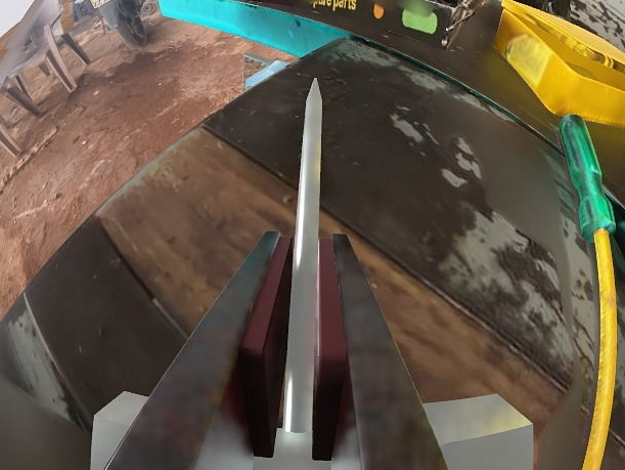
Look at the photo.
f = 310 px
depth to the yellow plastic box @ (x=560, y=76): 157 mm.
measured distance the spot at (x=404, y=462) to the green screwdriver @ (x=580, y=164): 206 mm.
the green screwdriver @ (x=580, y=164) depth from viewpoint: 136 mm.
